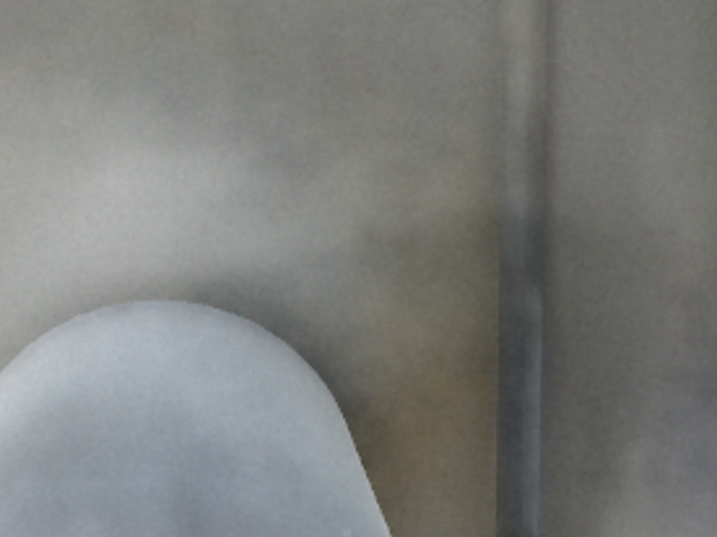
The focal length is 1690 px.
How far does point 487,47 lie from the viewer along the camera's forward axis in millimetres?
156

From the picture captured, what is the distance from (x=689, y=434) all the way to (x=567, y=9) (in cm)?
4.0

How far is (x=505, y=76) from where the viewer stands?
0.515 feet

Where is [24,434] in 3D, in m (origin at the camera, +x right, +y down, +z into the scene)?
(-0.025, 0.012, 0.124)

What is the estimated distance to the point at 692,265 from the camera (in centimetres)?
12.6

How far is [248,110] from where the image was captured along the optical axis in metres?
0.15

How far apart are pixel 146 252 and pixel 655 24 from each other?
0.05 m

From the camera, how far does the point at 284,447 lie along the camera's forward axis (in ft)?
0.41

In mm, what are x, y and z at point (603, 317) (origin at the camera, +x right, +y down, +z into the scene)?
(21, 4, 145)

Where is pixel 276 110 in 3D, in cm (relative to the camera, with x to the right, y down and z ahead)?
(-0.8, -1.5, 15.6)

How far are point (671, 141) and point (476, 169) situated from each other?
1.31 inches

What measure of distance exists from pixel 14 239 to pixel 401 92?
0.04 metres

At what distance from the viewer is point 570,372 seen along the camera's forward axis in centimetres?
15.4

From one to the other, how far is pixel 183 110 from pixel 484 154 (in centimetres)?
2.8

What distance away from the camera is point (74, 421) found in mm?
124

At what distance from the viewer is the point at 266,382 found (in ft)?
0.46

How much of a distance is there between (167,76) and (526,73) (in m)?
0.03

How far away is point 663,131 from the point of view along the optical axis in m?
0.13
